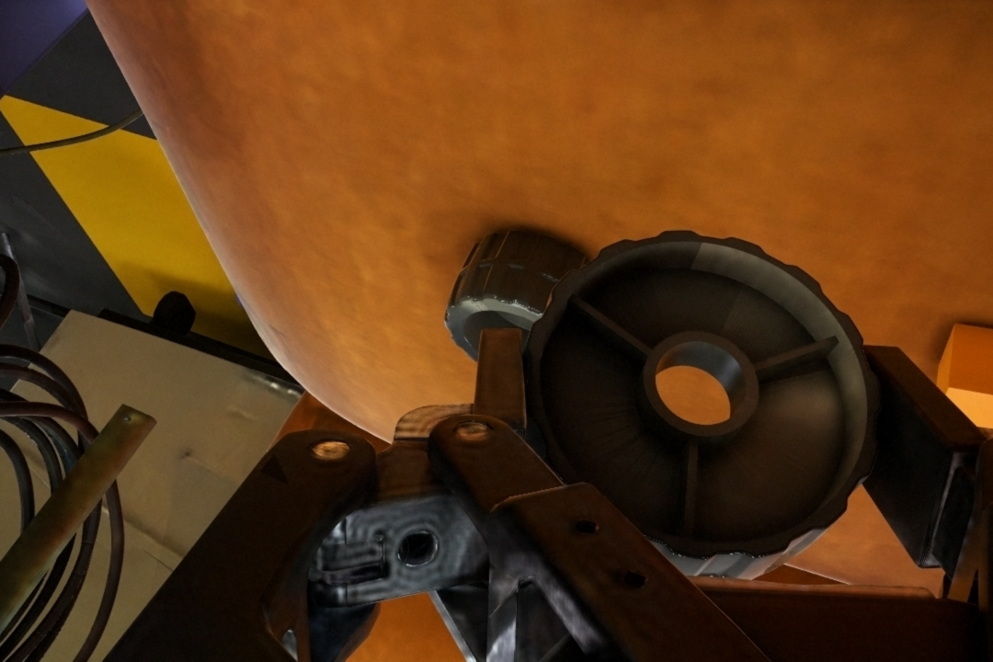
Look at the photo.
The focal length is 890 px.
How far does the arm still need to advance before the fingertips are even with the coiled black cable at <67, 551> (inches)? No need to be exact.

8 inches

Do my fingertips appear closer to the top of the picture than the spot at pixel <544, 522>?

yes

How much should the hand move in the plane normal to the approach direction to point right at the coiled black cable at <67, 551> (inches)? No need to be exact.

10 inches left / 7 inches down

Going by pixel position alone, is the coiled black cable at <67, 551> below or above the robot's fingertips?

below

